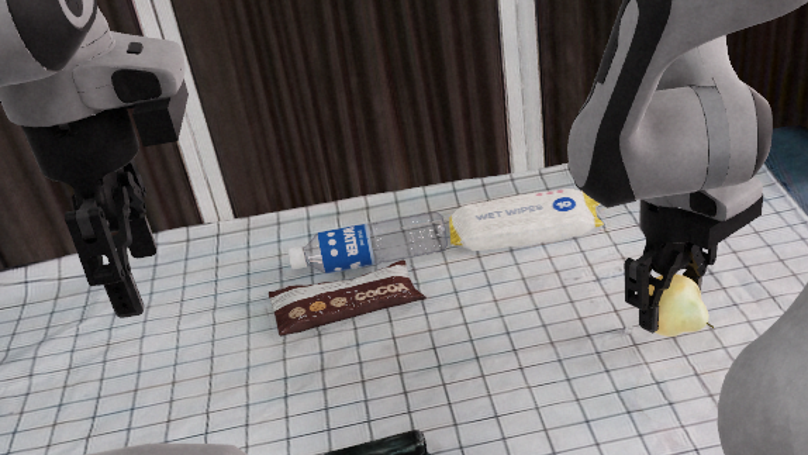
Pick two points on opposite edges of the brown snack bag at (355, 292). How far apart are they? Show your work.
Real span: about 19.3 cm
Edges: (274, 314), (410, 278)
Span in the image = sqrt((410 - 274)^2 + (314 - 278)^2) = 141 px
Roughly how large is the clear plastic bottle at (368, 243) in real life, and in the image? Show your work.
Real span: about 20.5 cm
Edges: (304, 256), (446, 229)
Span in the image = sqrt((446 - 304)^2 + (256 - 229)^2) = 145 px
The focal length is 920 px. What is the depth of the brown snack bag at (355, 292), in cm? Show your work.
Distance = focal length * real span / span in the image = 920 * 19.3 / 141 = 125.9 cm
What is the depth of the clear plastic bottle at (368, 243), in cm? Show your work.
Distance = focal length * real span / span in the image = 920 * 20.5 / 145 = 130.1 cm
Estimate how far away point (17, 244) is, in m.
1.40
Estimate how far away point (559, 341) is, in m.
1.14
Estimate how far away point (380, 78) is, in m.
1.43
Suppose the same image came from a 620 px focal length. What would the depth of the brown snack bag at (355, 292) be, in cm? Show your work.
Distance = focal length * real span / span in the image = 620 * 19.3 / 141 = 84.9 cm
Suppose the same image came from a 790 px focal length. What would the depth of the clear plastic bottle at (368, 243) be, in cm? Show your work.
Distance = focal length * real span / span in the image = 790 * 20.5 / 145 = 111.7 cm
